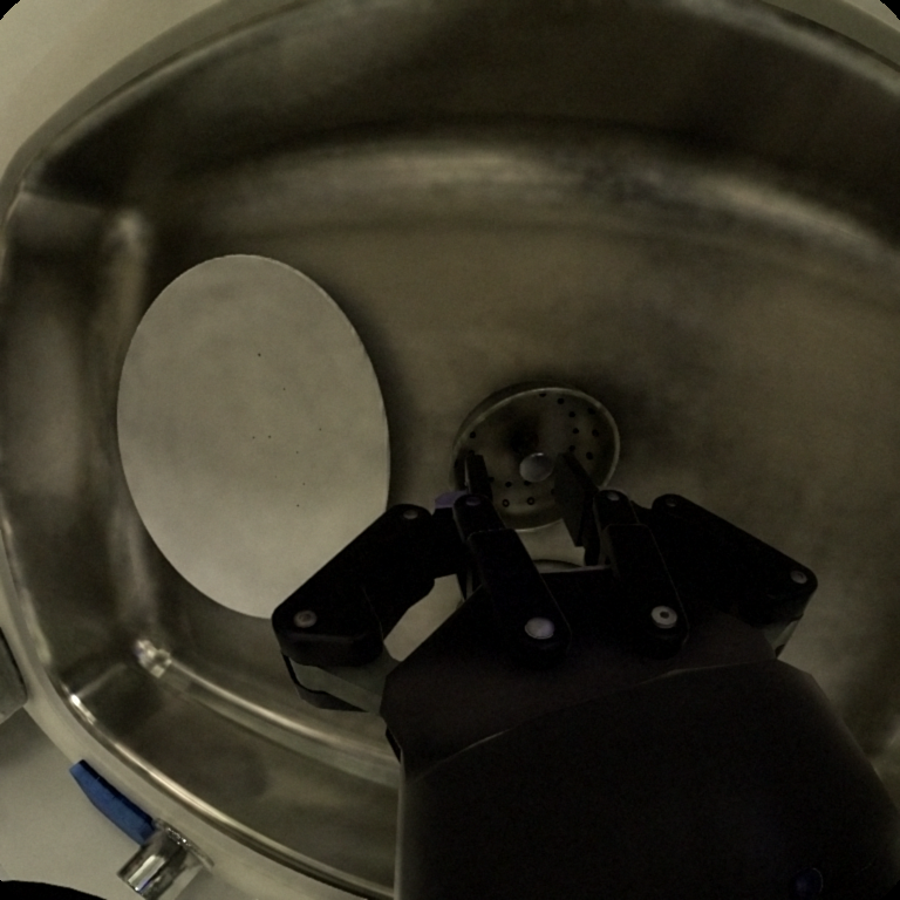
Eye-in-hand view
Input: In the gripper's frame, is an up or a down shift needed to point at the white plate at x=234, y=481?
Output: Down
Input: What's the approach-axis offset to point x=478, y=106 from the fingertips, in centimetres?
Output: 3.8 centimetres
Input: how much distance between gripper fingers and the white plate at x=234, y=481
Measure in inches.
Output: 7.8 inches
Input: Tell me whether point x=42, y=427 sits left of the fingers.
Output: Yes
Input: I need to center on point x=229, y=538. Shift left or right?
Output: Left
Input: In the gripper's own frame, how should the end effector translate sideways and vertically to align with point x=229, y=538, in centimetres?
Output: 18.5 centimetres left, 8.5 centimetres down
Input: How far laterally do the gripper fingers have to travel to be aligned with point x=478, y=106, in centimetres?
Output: 1.7 centimetres left
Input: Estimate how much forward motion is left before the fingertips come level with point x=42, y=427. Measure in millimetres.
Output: 49 millimetres
